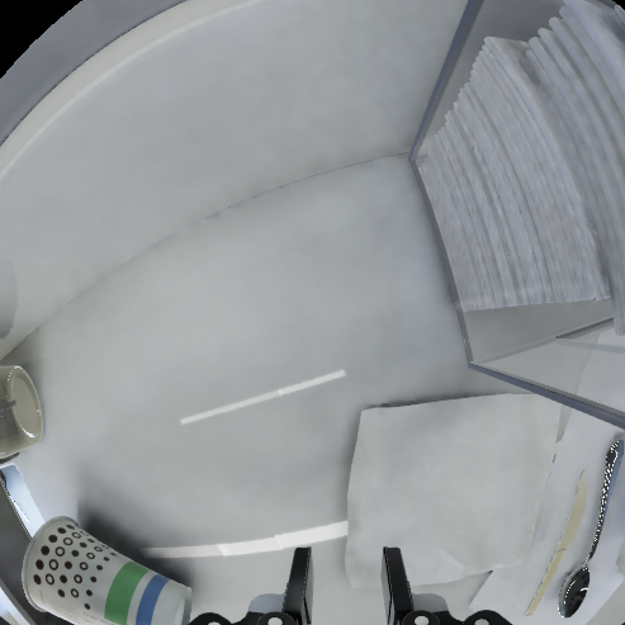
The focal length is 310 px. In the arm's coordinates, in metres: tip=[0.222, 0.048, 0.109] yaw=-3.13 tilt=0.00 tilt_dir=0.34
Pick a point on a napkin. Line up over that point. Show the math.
Napkin: pixel (430, 481)
Spot straight below the gripper: (348, 519)
Gap right in the picture ≈ 0.044 m
Gap up in the picture ≈ 0.019 m
Picture right, in the arm's axes = (cos(yaw), sin(yaw)) = (cos(-3.13), sin(-3.13)) = (-1.000, -0.012)
Picture up, in the arm's axes = (-sin(yaw), cos(yaw)) = (0.012, -1.000)
Move = gap right × picture right + gap up × picture up = 0.044 × (-1.000, -0.012) + 0.019 × (0.012, -1.000) = (-0.044, -0.020) m
Target = tip + move = (0.222, 0.048) + (-0.044, -0.020) = (0.178, 0.028) m
Distance to move = √((-0.044)² + (-0.020)²) = 0.048 m
Already lined up (within 0.02 m)? 0.048 ≥ 0.02, so no
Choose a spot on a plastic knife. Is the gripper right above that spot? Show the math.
Plastic knife: pixel (581, 489)
Spot straight below the gripper: (348, 519)
Gap right in the picture ≈ 0.158 m
Gap up in the picture ≈ -0.004 m
Picture right, in the arm's axes = (cos(yaw), sin(yaw)) = (cos(-3.13), sin(-3.13)) = (-1.000, -0.012)
Picture up, in the arm's axes = (-sin(yaw), cos(yaw)) = (0.012, -1.000)
Move = gap right × picture right + gap up × picture up = 0.158 × (-1.000, -0.012) + (-0.004) × (0.012, -1.000) = (-0.158, 0.002) m
Target = tip + move = (0.222, 0.048) + (-0.158, 0.002) = (0.064, 0.050) m
Distance to move = √((-0.158)² + 0.002²) = 0.158 m
Lined up (within 0.02 m)? 0.158 ≥ 0.02, so no
